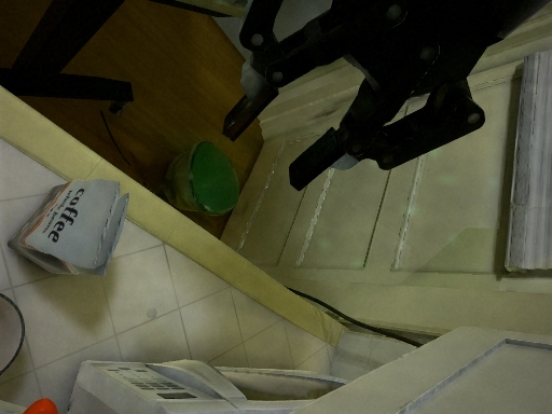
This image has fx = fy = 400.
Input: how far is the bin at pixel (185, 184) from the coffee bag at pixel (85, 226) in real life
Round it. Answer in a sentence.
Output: The distance separating the coffee bag at pixel (85, 226) and the bin at pixel (185, 184) is roughly 1.10 metres.
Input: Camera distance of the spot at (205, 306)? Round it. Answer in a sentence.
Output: Looking through the camera, the spot at (205, 306) is about 0.70 metres away.
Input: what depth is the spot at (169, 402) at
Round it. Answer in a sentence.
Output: The camera is separated from the spot at (169, 402) by 0.38 metres.
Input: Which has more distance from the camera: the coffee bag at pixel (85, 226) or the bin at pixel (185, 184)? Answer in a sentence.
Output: Ranking the bin at pixel (185, 184) and the coffee bag at pixel (85, 226) by depth, the farther comes out as the bin.
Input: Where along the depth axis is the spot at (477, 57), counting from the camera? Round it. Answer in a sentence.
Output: Measured from the camera, the spot at (477, 57) is 0.19 metres away.
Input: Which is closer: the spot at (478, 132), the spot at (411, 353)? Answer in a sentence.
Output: In the depth comparison of the spot at (478, 132) and the spot at (411, 353), the closer one is the spot at (411, 353).
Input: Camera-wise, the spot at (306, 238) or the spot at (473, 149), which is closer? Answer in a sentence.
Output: The nearer to the camera, of the spot at (306, 238) and the spot at (473, 149), is the spot at (473, 149).
